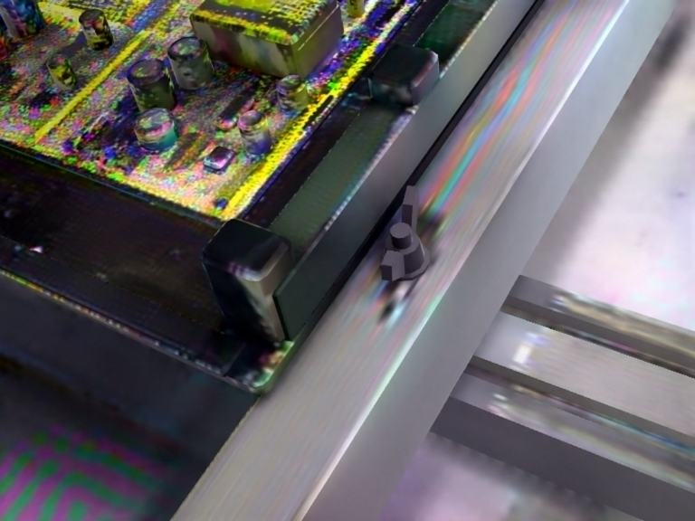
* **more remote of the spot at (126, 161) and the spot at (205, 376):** spot at (205, 376)
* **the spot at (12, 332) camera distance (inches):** 11.9
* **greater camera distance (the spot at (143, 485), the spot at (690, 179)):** spot at (690, 179)
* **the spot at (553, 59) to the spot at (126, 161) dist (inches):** 4.7
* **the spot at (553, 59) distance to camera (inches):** 10.0
